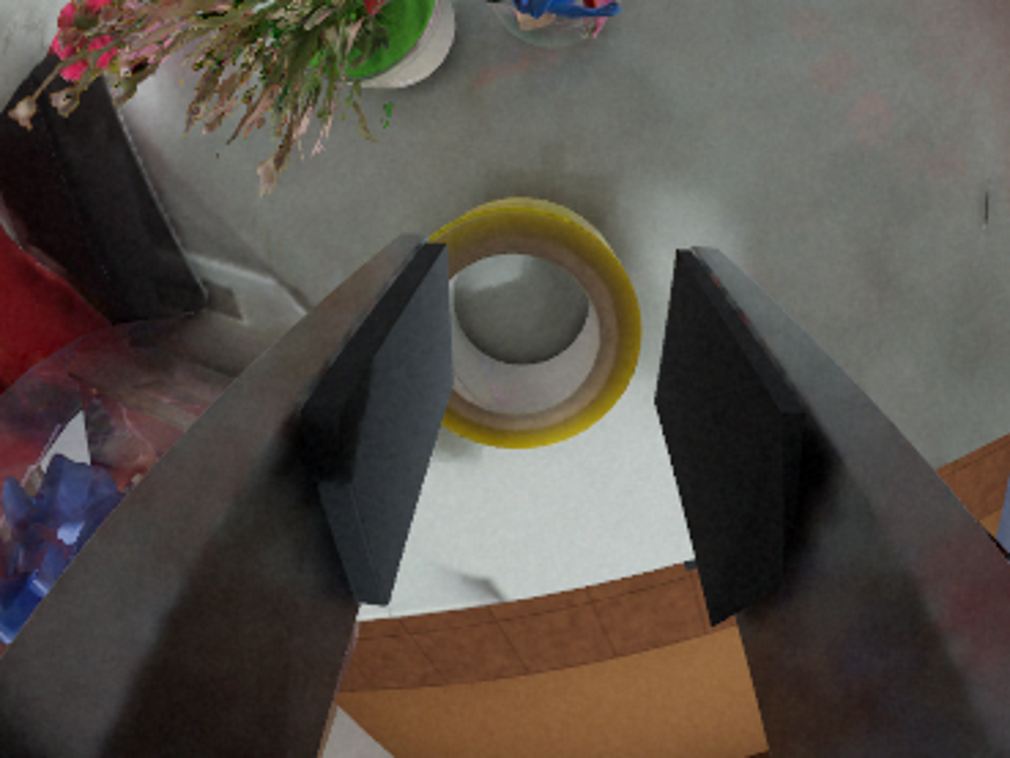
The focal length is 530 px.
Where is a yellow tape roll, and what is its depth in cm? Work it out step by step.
Location: (532, 414)
Opposite edges: (531, 199), (546, 445)
Span in pixels = sqrt((546 - 531)^2 + (445 - 199)^2) = 246 px
Actual span: about 11.8 cm
Distance = focal length * actual span / span in pixels = 530 * 11.8 / 246 = 25.4 cm
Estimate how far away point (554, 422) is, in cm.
25.4
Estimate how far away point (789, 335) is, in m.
0.046
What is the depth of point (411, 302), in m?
0.052
